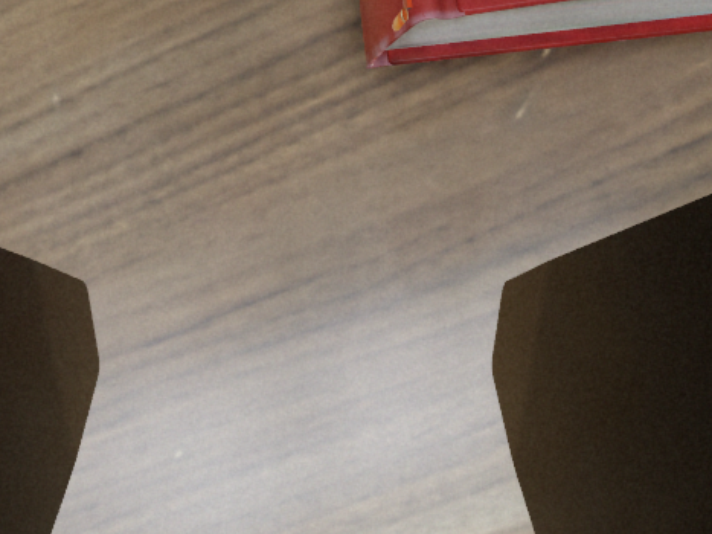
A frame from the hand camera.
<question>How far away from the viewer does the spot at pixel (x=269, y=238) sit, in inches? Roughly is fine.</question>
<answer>10</answer>
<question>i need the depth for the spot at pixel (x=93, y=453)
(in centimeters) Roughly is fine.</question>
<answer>26</answer>
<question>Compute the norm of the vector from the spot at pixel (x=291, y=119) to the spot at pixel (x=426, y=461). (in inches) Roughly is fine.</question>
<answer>4</answer>
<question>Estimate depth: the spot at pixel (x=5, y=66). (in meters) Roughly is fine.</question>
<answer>0.26</answer>
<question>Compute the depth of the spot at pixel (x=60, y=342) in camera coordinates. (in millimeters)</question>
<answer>85</answer>
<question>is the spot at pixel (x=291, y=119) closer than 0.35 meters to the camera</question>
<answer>Yes</answer>
